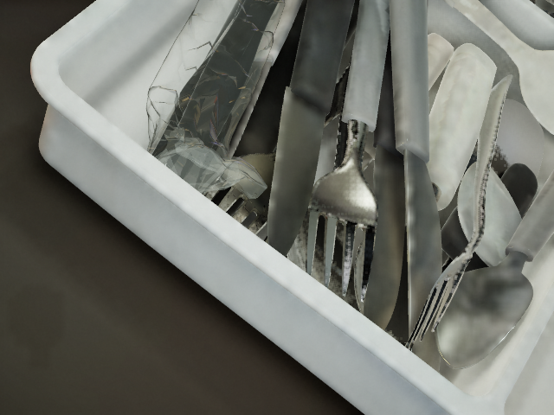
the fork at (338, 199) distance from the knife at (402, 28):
4 in
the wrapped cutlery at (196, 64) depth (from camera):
21 in
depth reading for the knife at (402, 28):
24 in
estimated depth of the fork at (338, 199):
22 in
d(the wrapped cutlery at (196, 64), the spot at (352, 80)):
3 in
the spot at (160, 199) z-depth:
20 in
